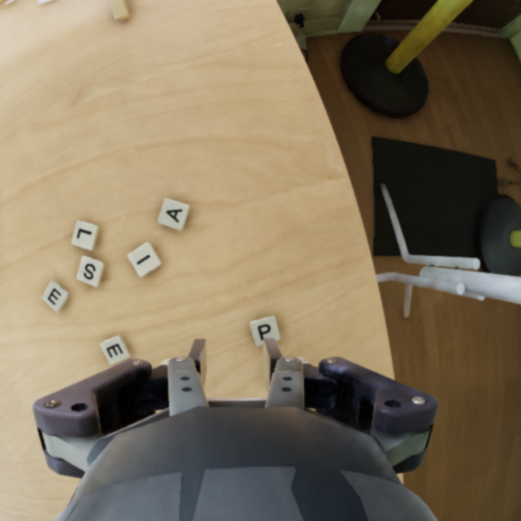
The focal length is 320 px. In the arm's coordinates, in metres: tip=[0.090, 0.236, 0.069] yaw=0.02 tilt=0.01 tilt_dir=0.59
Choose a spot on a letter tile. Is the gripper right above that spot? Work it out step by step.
Letter tile: at (171, 215)
Where the gripper would land: (233, 333)
Gap right in the image ≈ -0.043 m
Gap up in the image ≈ 0.085 m
Image right, in the arm's axes = (cos(yaw), sin(yaw)) = (cos(0.02), sin(0.02)) = (1.000, 0.020)
Image up, in the arm's axes = (-sin(yaw), cos(yaw)) = (-0.020, 1.000)
Move = gap right × image right + gap up × image up = -0.043 × (1.000, 0.020) + 0.085 × (-0.020, 1.000) = (-0.045, 0.084) m
Target = tip + move = (0.090, 0.236) + (-0.045, 0.084) = (0.045, 0.320) m
Length of the move = √((-0.045)² + 0.084²) = 0.095 m
Lined up (within 0.02 m)? 0.095 ≥ 0.02, so no
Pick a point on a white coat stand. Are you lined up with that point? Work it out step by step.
White coat stand: at (477, 288)
Where the gripper would land: (233, 333)
Gap right in the image ≈ 0.387 m
Gap up in the image ≈ -0.001 m
Image right, in the arm's axes = (cos(yaw), sin(yaw)) = (cos(0.02), sin(0.02)) = (1.000, 0.020)
Image up, in the arm's axes = (-sin(yaw), cos(yaw)) = (-0.020, 1.000)
Move = gap right × image right + gap up × image up = 0.387 × (1.000, 0.020) + (-0.001) × (-0.020, 1.000) = (0.387, 0.007) m
Target = tip + move = (0.090, 0.236) + (0.387, 0.007) = (0.477, 0.243) m
Length of the move = √(0.387² + 0.007²) = 0.387 m
Lined up (within 0.02 m)? 0.387 ≥ 0.02, so no
